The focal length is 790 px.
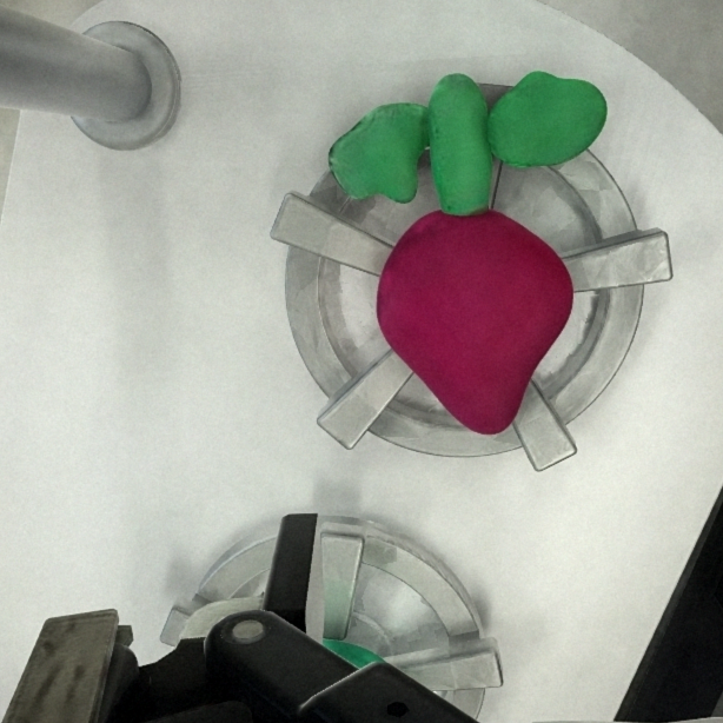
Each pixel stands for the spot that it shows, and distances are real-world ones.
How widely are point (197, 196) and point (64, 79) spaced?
8.5 cm

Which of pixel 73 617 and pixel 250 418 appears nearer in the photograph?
pixel 73 617

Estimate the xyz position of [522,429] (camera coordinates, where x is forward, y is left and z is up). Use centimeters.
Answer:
(28.5, -5.8, -2.4)

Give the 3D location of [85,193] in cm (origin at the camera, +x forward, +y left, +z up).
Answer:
(30.2, 10.5, 6.4)

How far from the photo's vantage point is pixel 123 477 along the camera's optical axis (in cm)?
33.1

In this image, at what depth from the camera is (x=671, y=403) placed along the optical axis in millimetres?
306

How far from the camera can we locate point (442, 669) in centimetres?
31.3

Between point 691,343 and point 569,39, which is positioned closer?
point 569,39

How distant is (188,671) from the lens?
0.108m

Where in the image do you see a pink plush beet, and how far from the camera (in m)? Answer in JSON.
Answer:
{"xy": [503, 285], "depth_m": 0.238}

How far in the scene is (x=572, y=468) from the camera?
0.315 metres

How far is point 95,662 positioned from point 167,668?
1.7cm

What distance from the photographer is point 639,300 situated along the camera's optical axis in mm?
285

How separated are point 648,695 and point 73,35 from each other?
82.0cm

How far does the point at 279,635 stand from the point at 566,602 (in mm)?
252

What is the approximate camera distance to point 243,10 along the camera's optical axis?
28.2 centimetres

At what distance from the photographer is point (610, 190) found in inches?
10.87

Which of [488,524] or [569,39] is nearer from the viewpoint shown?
[569,39]
